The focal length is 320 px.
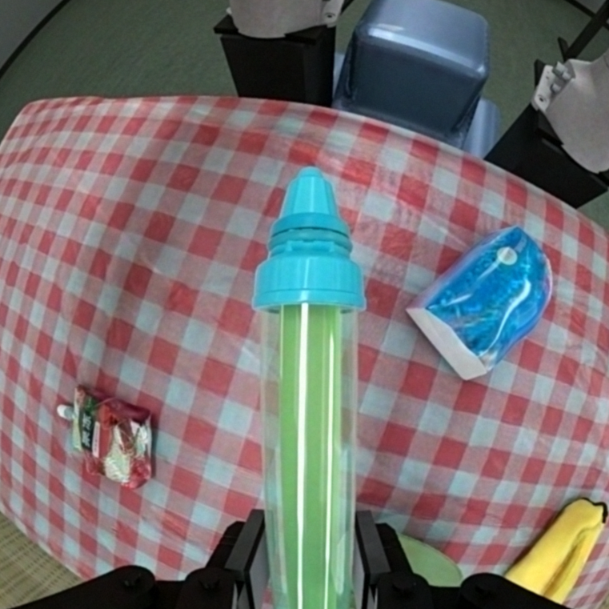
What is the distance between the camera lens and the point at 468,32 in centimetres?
31.1

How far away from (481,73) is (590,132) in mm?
171

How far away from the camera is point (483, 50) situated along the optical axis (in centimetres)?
30.7

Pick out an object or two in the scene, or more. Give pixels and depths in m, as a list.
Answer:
- green toy water pump (310, 381): 0.073 m
- blue plastic pack (502, 297): 0.223 m
- red pouch (118, 446): 0.253 m

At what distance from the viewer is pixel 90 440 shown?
0.855 feet

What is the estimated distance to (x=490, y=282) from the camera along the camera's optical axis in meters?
0.23

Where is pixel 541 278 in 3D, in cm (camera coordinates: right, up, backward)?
(20.9, 2.5, -22.6)

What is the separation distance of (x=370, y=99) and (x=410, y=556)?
2.039 ft

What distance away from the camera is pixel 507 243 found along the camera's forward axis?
9.19 inches

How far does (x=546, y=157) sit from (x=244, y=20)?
18.88 inches

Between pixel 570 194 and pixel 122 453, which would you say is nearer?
pixel 122 453

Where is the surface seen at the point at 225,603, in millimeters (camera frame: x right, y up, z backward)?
(-18, -61, -43)

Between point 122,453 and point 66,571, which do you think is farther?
point 66,571

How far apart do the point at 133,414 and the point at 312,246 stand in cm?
29.3

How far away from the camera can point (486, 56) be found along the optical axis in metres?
0.31

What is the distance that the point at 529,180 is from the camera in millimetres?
400

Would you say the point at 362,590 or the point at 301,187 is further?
the point at 301,187

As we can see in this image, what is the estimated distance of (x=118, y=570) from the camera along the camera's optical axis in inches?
1.84
